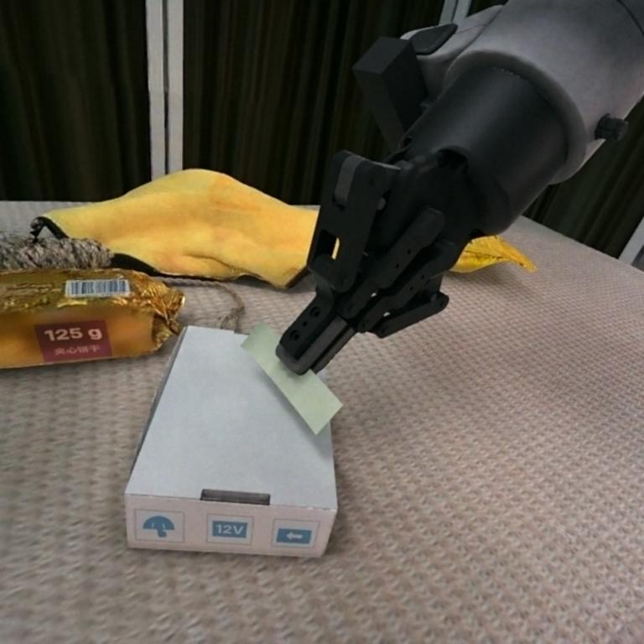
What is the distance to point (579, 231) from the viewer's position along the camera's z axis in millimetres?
1071

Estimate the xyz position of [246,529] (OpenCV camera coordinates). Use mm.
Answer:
(-35, 96, 197)

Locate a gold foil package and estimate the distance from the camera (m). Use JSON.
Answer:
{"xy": [50, 317], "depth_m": 0.267}

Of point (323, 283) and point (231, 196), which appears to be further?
point (231, 196)

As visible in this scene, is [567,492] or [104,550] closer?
[104,550]

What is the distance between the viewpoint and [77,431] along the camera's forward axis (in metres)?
0.25

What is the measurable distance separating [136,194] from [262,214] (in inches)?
5.30

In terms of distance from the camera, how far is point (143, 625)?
17.5cm

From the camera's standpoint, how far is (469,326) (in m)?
0.44

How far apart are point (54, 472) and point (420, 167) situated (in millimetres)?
241

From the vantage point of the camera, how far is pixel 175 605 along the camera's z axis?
0.602ft

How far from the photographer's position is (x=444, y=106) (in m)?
0.21

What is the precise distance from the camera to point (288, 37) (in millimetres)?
732

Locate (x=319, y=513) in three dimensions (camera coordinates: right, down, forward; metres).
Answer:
(-0.001, 0.087, 0.193)

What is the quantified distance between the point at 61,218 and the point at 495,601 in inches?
17.33

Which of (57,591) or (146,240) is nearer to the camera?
(57,591)

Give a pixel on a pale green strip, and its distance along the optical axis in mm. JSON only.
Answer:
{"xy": [310, 401], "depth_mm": 211}

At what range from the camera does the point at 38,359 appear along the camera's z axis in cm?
27.8

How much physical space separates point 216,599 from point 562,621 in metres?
0.17
